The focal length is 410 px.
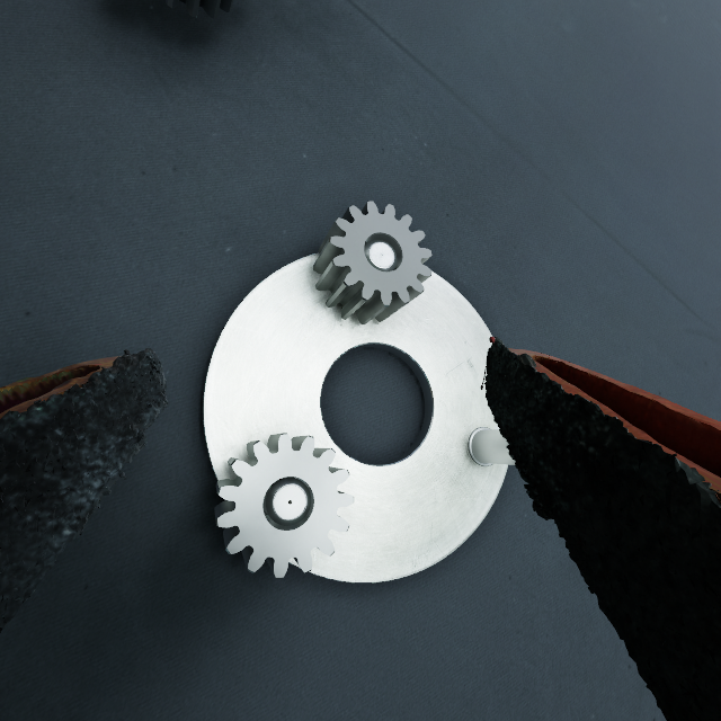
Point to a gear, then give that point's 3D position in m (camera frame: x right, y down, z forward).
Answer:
[354,228], at (-0.002, -0.049, 0.150)

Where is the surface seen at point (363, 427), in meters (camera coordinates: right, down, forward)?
(0.001, 0.029, 0.173)

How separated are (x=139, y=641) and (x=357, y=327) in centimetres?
13.3

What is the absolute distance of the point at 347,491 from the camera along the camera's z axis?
15.7 cm

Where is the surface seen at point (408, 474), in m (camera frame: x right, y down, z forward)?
(0.020, 0.047, 0.167)

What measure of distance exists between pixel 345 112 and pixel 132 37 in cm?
9.4

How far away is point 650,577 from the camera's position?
0.115 feet

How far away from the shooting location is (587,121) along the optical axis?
0.878ft

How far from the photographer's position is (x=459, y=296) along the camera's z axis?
0.635ft

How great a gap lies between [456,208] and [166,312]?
152 millimetres

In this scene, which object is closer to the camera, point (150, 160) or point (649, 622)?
point (649, 622)

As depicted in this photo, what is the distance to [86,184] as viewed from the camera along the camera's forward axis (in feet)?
0.503

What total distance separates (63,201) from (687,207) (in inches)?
14.67

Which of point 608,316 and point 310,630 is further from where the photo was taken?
point 608,316

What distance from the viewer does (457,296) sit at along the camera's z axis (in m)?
0.193

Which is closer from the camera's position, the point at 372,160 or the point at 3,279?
the point at 3,279

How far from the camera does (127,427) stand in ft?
0.207

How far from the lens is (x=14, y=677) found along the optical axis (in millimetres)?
120
